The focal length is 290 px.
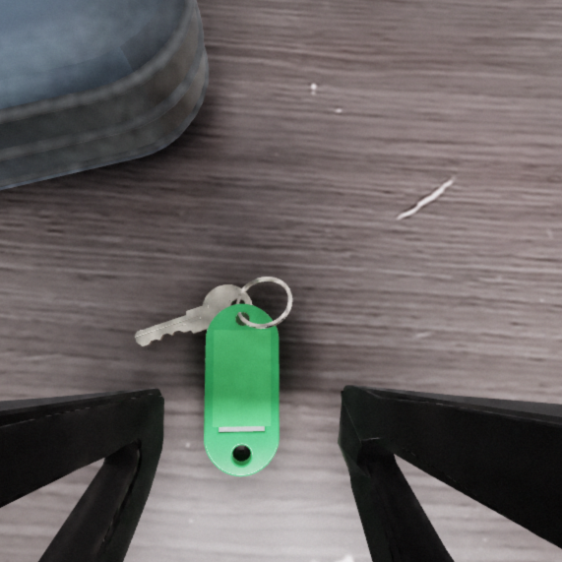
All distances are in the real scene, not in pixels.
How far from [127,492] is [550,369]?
124 mm

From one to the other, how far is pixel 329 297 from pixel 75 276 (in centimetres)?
8.4

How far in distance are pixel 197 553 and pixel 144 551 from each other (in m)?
0.02

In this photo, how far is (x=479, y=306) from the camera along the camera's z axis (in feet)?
0.33

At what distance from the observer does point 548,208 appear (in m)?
0.11

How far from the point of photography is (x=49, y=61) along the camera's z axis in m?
0.06

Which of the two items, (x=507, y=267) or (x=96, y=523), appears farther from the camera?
(x=507, y=267)

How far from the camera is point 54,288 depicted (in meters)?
0.09

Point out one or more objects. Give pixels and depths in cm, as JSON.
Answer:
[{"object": "green key tag", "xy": [227, 361], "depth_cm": 8.3}]

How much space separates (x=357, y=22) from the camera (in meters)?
0.12

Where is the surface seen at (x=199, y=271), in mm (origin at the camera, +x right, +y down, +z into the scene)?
(-28, -2, 94)

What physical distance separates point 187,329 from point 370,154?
0.284 feet

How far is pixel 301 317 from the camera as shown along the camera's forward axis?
0.307 ft

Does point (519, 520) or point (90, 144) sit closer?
point (519, 520)

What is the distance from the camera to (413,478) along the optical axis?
8.6 cm

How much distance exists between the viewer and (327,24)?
0.386ft

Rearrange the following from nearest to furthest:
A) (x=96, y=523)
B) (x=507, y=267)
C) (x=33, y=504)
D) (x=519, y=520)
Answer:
(x=519, y=520) < (x=96, y=523) < (x=33, y=504) < (x=507, y=267)

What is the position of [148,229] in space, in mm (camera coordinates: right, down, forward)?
(-46, -16, 95)
